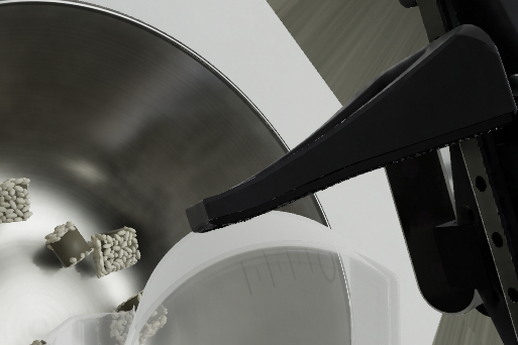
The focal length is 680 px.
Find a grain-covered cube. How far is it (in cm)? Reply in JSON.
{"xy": [113, 247], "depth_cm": 31.9}
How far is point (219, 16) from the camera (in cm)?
49.1
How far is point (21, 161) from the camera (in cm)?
31.0
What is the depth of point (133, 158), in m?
0.333
